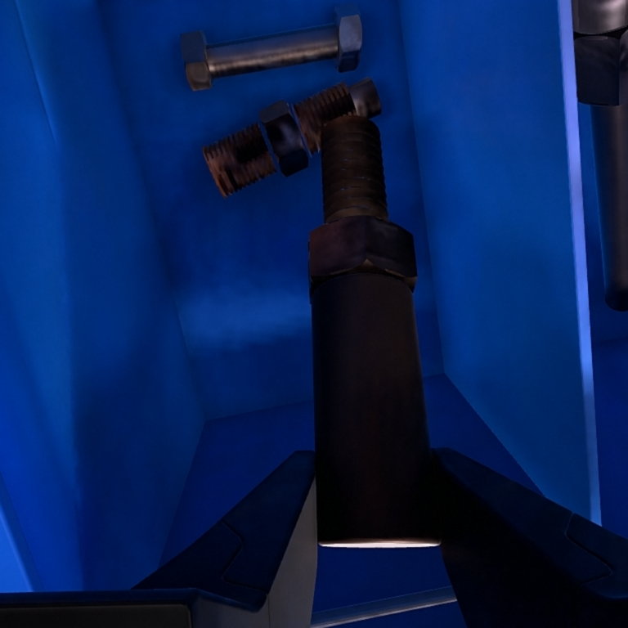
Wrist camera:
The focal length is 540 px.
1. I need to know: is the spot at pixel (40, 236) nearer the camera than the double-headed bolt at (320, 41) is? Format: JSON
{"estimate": true}
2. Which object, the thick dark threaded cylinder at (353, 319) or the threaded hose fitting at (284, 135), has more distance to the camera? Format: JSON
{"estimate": "threaded hose fitting"}
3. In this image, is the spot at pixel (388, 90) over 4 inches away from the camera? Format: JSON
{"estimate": true}
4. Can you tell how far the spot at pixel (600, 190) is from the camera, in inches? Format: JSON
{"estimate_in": 6.5}
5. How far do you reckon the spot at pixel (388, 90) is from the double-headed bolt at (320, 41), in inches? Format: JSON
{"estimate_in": 1.3}
